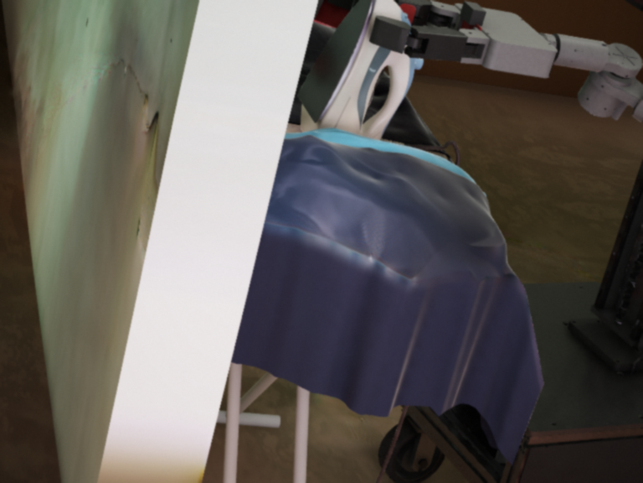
[request] Judge whether the dark blue garment at 455,322 lies more than 4 feet away from the camera. (Y/N)
[reply] Y
[request] Between pixel 334,3 and pixel 372,225, what's closest to the camera?
[reply] pixel 372,225
[request] is the camera less than 7 feet away from the iron cord at 401,421
(Y/N)
[reply] N
[request] Please report how much more distance separates the camera from pixel 569,407 than from pixel 506,393. [feet]
[reply] 1.8
[request] From where this photo was taken, how far away is pixel 534,473 (feet)?
[reply] 9.8
[request] From the viewpoint of this shot, is pixel 459,408 under 8 feet away? (Y/N)
[reply] N
